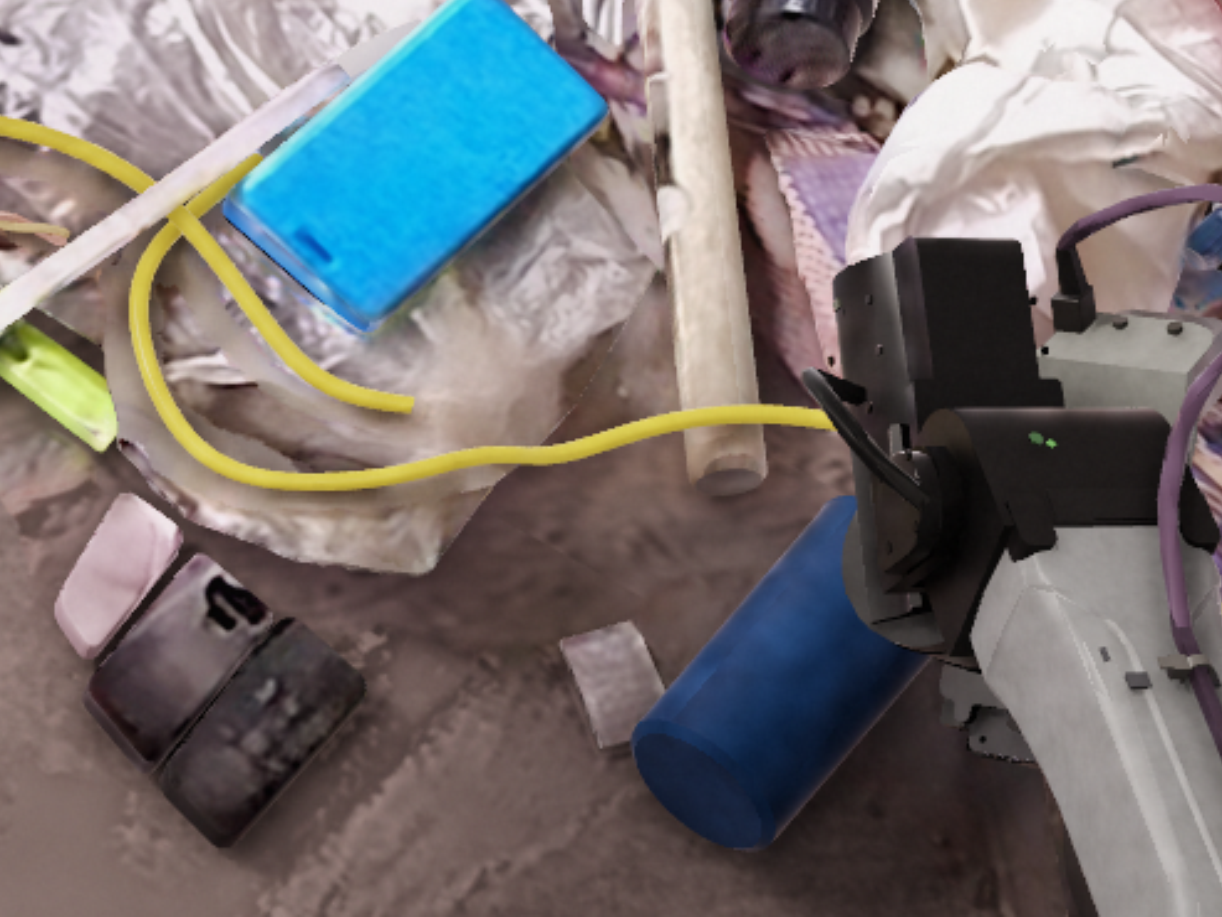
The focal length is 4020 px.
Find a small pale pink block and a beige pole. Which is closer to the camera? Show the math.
Small pale pink block: at (92, 583), depth ≈ 143.0 cm
Beige pole: at (687, 18), depth ≈ 157.7 cm
Depths: 143.0 < 157.7
Closer: small pale pink block
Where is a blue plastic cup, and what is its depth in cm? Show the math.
Position in the image: (757, 769)
Edges: (724, 622), (859, 738)
Apparent size = √((859 - 724)² + (738 - 622)²) = 178 px
True size ≈ 6.5 cm
Depth = focal length · true size / apparent size = 4020 · 6.5 / 178 = 146.8 cm
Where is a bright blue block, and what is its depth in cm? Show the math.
Position in the image: (390, 142)
Edges: (349, 85), (482, 235)
Apparent size = √((482 - 349)² + (235 - 85)²) = 200 px
True size ≈ 7.7 cm
Depth = focal length · true size / apparent size = 4020 · 7.7 / 200 = 154.8 cm
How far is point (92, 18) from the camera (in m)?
1.539
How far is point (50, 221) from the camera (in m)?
1.498
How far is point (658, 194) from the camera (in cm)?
156.0
